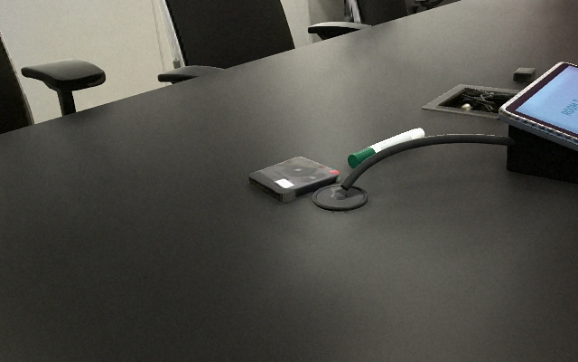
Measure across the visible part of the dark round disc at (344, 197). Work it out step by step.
Physical size ≈ 6.0 cm
Edge pixels: (312, 197), (368, 197)
Apparent size = 368 - 312 = 56 px
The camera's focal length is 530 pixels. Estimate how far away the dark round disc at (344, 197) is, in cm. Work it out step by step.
Distance from the camera = focal length * physical size / apparent size = 530 * 6.0 / 56 = 56.8 cm
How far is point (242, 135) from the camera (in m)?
0.792
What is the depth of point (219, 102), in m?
0.964
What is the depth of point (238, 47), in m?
1.662
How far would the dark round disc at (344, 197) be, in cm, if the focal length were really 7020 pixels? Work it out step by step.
Distance from the camera = focal length * physical size / apparent size = 7020 * 6.0 / 56 = 752.1 cm
